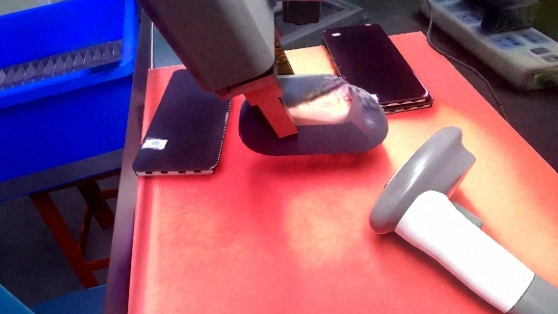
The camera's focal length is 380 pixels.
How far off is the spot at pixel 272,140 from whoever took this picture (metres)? 0.297m
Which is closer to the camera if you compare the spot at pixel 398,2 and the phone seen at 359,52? The phone seen at 359,52
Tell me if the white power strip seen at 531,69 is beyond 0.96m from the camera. No
